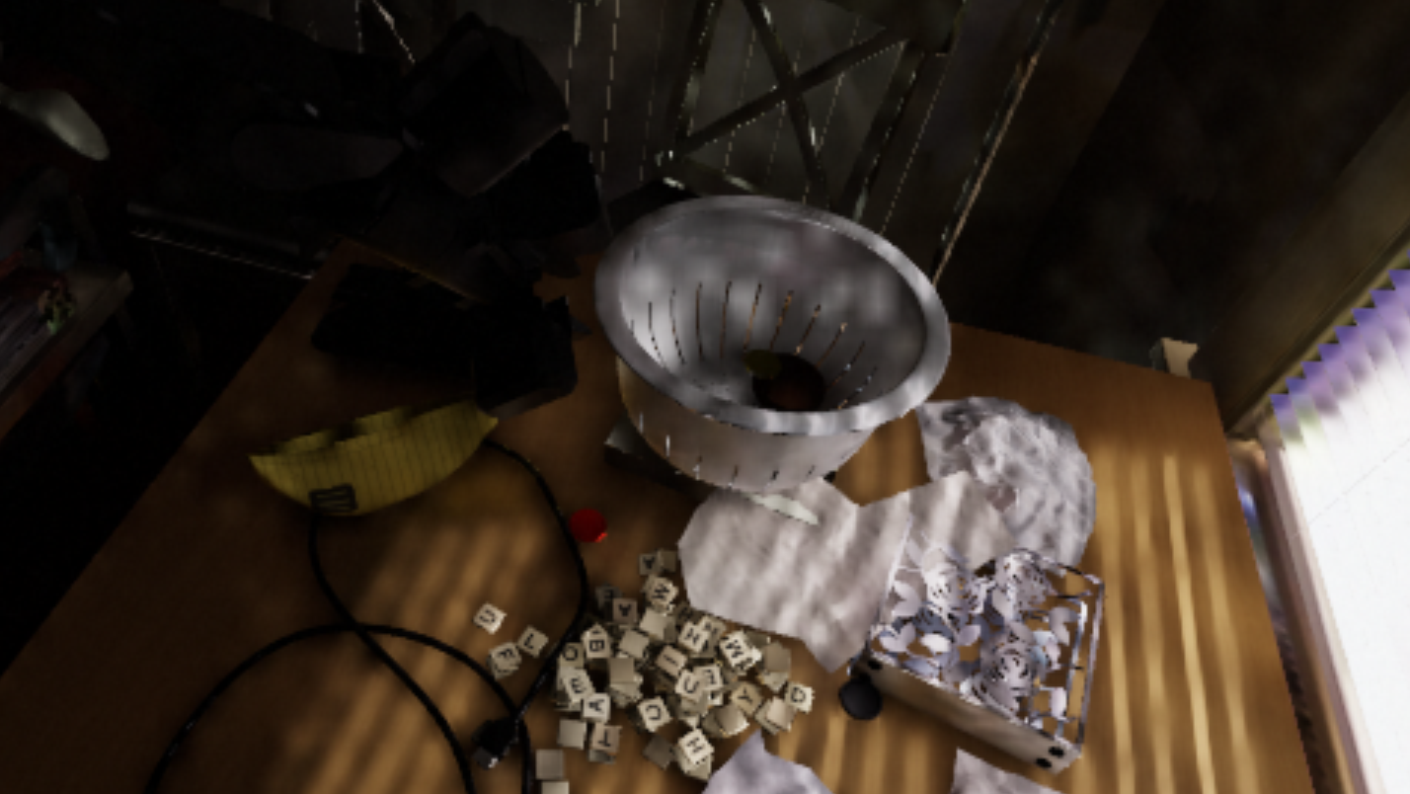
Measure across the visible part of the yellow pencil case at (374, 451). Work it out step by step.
Real size ~ 7.6 cm
Edge pixels: (364, 414), (390, 503)
Size in the image = sqrt((390 - 364)**2 + (503 - 414)**2) = 93 px
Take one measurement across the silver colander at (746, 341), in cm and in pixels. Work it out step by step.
Real size ~ 25.3 cm
Edge pixels: (619, 382), (930, 282)
Size in the image = sqrt((930 - 619)**2 + (382 - 282)**2) = 327 px
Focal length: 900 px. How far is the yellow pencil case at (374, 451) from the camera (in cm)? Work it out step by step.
Distance = focal length * real size / size in the image = 900 * 7.6 / 93 = 73.5 cm
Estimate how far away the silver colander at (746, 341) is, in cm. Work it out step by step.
Distance = focal length * real size / size in the image = 900 * 25.3 / 327 = 69.6 cm
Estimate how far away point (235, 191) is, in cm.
141.8
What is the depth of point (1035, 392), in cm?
88.5
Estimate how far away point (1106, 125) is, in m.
1.418
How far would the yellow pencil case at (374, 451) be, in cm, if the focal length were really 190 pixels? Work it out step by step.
Distance = focal length * real size / size in the image = 190 * 7.6 / 93 = 15.5 cm
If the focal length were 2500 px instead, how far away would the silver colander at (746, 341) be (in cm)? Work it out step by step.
Distance = focal length * real size / size in the image = 2500 * 25.3 / 327 = 193.4 cm
